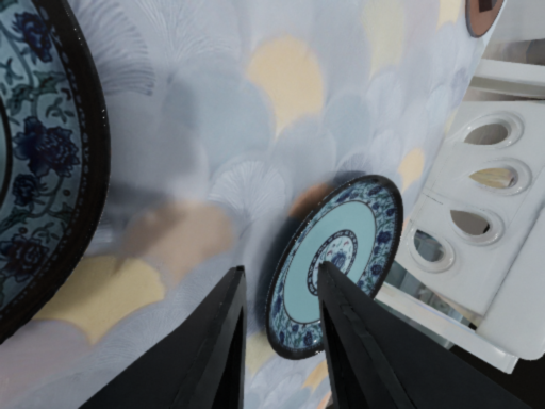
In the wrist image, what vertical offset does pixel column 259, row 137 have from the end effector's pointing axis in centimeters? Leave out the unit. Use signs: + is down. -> -3.3
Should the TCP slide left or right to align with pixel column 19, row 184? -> left
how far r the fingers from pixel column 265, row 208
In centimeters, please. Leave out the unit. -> 7.7
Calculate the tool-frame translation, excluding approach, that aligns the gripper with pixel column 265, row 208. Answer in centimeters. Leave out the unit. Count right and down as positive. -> -0.7, 1.3
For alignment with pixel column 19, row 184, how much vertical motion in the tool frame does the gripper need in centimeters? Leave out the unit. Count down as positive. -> -3.5
